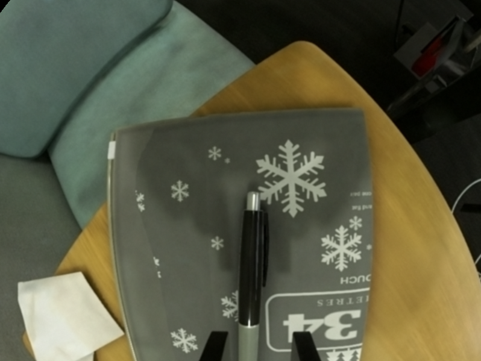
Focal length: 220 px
* **fingertips to the white napkin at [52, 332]:** Left 189 millimeters / down 57 millimeters / forward 35 millimeters
* **estimated depth of the point at [368, 181]:** 117 millimeters
* **horizontal and vertical end effector correction for the point at [90, 252]:** Left 130 millimeters / up 24 millimeters
* **the point at [90, 252] distance along gripper axis:** 54 millimeters
